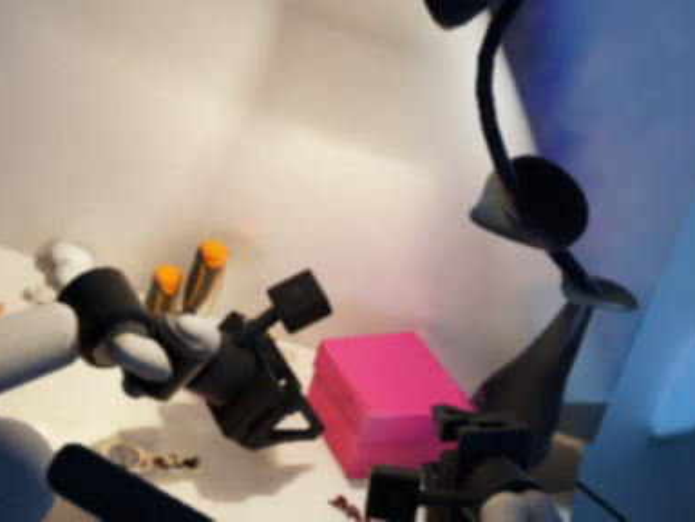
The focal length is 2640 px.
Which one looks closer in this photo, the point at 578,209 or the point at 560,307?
the point at 578,209

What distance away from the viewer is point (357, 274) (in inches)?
92.59

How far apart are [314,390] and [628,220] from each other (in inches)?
12.31

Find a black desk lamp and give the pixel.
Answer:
(533,388)

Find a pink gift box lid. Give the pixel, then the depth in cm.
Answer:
[357, 379], 226.6 cm

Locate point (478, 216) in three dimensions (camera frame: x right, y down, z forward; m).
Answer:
(0.107, -0.036, 2.159)

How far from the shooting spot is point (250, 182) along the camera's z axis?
232.0 cm

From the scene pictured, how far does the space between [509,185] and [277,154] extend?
25.1 cm

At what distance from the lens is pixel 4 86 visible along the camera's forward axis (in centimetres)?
231.2

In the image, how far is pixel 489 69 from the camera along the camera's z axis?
206.0cm

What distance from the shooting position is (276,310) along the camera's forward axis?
2.177 m

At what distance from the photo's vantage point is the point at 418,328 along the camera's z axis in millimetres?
2371

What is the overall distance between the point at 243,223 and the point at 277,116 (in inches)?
4.61

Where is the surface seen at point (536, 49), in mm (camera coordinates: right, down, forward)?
(157, -175, 2198)

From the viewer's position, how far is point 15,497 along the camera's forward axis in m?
1.748

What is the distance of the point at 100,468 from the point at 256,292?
779 millimetres

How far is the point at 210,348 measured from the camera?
2.146 m

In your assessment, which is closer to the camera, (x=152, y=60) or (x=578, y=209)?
(x=578, y=209)
